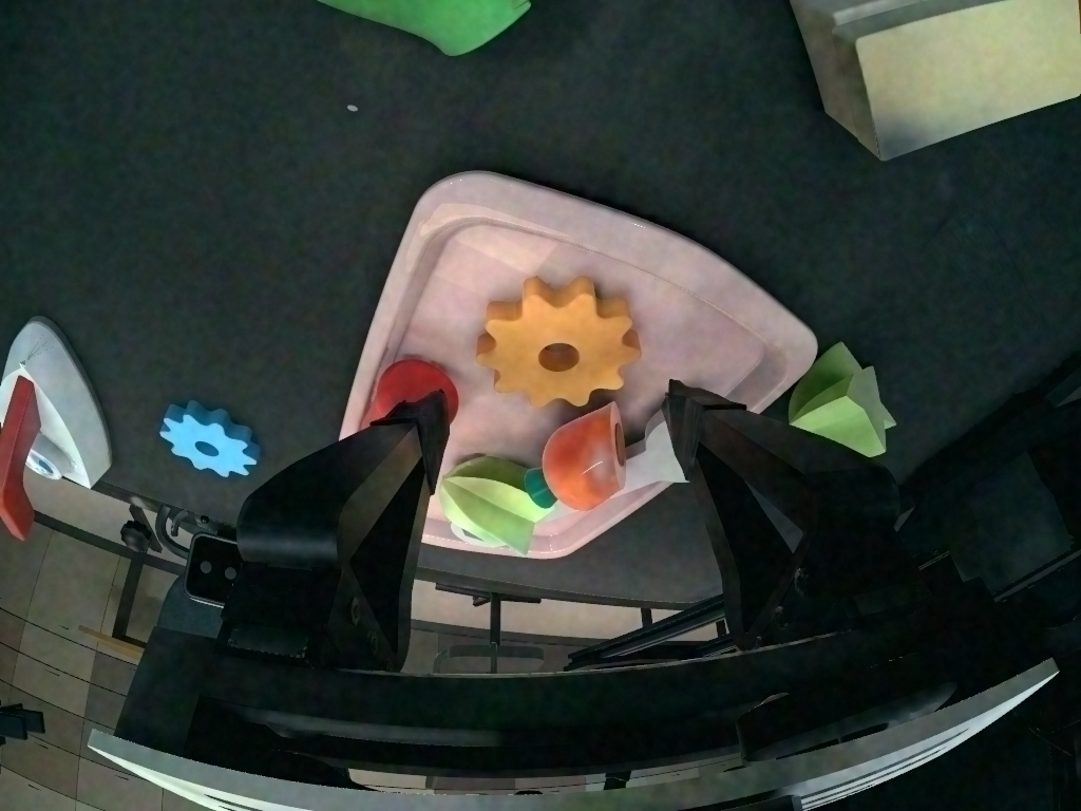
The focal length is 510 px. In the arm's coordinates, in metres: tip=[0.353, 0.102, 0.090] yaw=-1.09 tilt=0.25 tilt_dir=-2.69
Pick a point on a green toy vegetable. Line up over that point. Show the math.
Green toy vegetable: at (494, 495)
Spot straight below the gripper: (551, 327)
Offset right in the image ≈ -0.024 m
Offset up in the image ≈ -0.076 m
Image right, in the arm's axes = (cos(yaw), sin(yaw)) = (cos(-1.09), sin(-1.09)) = (0.462, -0.887)
Image up, in the arm's axes = (-sin(yaw), cos(yaw)) = (0.887, 0.462)
Move = offset right · image right + offset up · image up = -0.024 · (0.462, -0.887) + (-0.076) · (0.887, 0.462) = (-0.079, -0.014) m
New position = tip + move = (0.353, 0.102) + (-0.079, -0.014) = (0.274, 0.088) m
Length of the move = √((-0.079)² + (-0.014)²) = 0.080 m
Lined up before moving (within 0.02 m)? 0.080 ≥ 0.02, so no
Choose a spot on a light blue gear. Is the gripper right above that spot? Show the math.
Light blue gear: at (197, 434)
Spot straight below the gripper: (551, 327)
Offset right in the image ≈ -0.165 m
Offset up in the image ≈ -0.050 m
Image right, in the arm's axes = (cos(yaw), sin(yaw)) = (cos(-1.09), sin(-1.09)) = (0.462, -0.887)
Image up, in the arm's axes = (-sin(yaw), cos(yaw)) = (0.887, 0.462)
Move = offset right · image right + offset up · image up = -0.165 · (0.462, -0.887) + (-0.050) · (0.887, 0.462) = (-0.121, 0.123) m
New position = tip + move = (0.353, 0.102) + (-0.121, 0.123) = (0.232, 0.225) m
Length of the move = √((-0.121)² + 0.123²) = 0.173 m
Lined up (within 0.02 m)? 0.173 ≥ 0.02, so no
